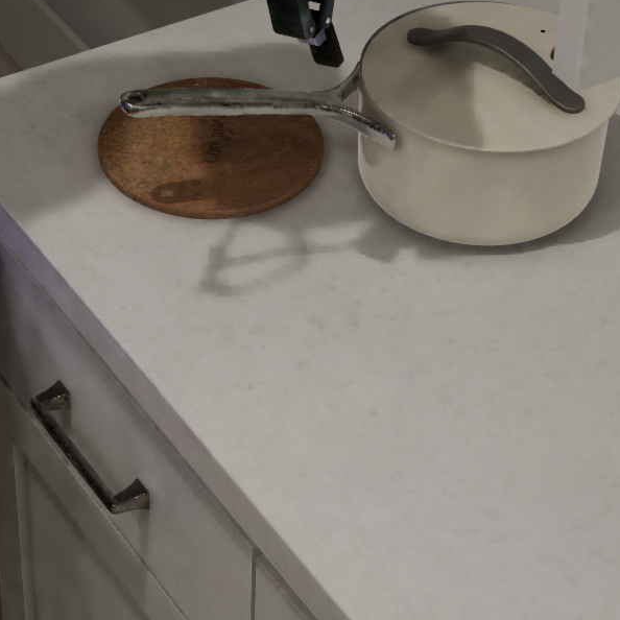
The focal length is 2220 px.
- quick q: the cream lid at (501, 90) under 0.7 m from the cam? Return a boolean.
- false
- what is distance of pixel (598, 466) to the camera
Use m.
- Looks like 1.55 m.
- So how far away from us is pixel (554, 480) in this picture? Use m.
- It's about 1.53 m away.
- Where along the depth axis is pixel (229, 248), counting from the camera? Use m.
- Close to 1.71 m.
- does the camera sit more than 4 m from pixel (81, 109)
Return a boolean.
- false
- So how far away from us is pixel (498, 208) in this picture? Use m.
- 1.68 m or so.
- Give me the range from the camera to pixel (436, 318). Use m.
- Estimated at 1.66 m.
